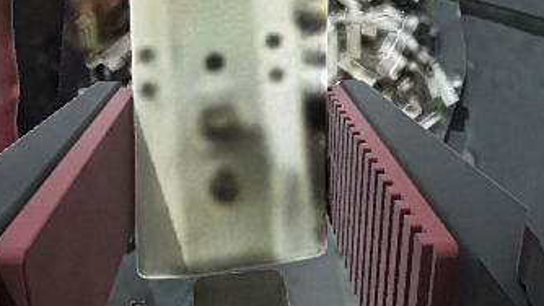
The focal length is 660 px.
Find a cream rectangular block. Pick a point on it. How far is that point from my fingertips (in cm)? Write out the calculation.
Where the fingertips would meet: pixel (232, 144), depth ≈ 12.2 cm
Cream rectangular block: pixel (266, 43), depth ≈ 11.5 cm
Ahead = object depth - fingertip depth = 11.5 - 12.2 = -0.7 cm
Right of the fingertips ≈ 0.6 cm
Down from the fingertips ≈ -1.7 cm
Distance = √(ahead² + right² + down²) = √((-0.7)² + 0.6² + (-1.7)²) = 1.9 cm
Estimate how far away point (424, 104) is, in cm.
20.8
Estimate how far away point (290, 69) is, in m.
0.115
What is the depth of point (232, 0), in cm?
11.5
